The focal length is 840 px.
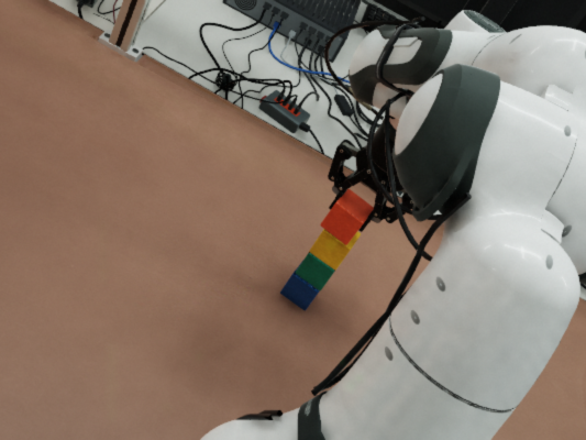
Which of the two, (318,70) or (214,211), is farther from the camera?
(318,70)

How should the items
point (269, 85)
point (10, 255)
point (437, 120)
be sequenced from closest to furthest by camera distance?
point (437, 120), point (10, 255), point (269, 85)

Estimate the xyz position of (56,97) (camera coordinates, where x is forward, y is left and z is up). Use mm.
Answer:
(1446, 404, 209)

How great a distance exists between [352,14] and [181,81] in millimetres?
561

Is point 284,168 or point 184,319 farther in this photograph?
point 284,168

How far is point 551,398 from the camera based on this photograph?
1465 millimetres

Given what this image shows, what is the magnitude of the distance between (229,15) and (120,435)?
1.12 metres

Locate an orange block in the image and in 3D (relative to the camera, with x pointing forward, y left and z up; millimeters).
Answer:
(346, 226), at (1227, -79, -9)

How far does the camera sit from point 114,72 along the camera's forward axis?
1566 millimetres

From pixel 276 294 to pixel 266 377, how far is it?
0.17 metres

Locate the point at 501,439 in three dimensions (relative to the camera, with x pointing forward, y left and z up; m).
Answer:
(1.343, -0.334, -0.351)

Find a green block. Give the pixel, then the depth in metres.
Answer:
(314,265), 1.298 metres

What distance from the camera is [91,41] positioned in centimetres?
160.1

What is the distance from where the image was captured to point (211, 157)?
4.973ft

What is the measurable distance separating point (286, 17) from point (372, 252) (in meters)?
0.65

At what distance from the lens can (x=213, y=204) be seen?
1.43 meters

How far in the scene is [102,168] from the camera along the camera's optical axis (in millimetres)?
1374

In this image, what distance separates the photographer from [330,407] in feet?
2.04

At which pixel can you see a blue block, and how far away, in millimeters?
(306, 290), 1326 millimeters

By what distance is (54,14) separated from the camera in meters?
1.61
